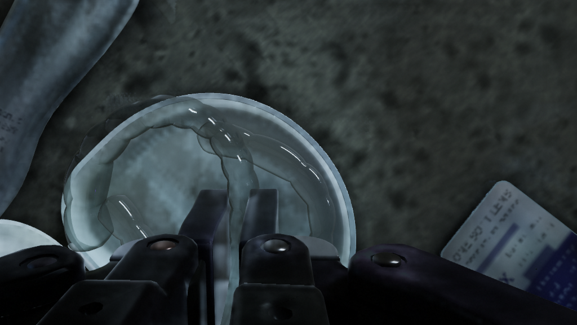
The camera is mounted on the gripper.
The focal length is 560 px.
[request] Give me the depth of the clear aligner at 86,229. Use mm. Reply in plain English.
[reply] The clear aligner at 86,229 lies at roughly 133mm from the camera.
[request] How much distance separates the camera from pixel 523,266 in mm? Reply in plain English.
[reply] Pixel 523,266 is at a depth of 162mm.
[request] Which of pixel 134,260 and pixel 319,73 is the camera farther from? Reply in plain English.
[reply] From the camera's viewpoint, the farther of pixel 134,260 and pixel 319,73 is pixel 319,73.
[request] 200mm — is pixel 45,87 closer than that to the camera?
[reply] yes
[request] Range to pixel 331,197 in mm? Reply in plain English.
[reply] Pixel 331,197 sits 168mm from the camera.
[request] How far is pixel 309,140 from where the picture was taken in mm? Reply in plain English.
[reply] The camera is separated from pixel 309,140 by 153mm.
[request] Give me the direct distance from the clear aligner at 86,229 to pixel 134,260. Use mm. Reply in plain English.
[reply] Straight-line distance, the clear aligner at 86,229 to pixel 134,260: 51mm.
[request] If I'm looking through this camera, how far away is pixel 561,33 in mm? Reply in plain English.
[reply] The depth at pixel 561,33 is 171mm.
